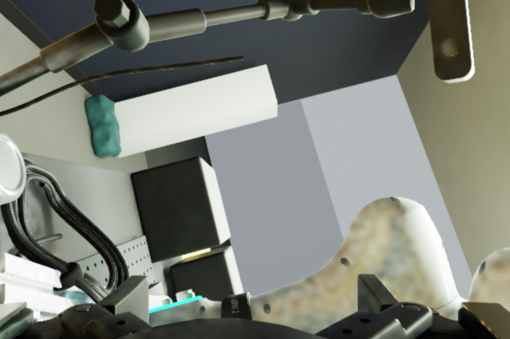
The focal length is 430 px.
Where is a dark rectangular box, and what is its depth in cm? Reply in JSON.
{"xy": [166, 191], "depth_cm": 87.4}
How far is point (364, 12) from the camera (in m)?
0.423
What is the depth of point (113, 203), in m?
0.739
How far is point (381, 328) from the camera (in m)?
0.103
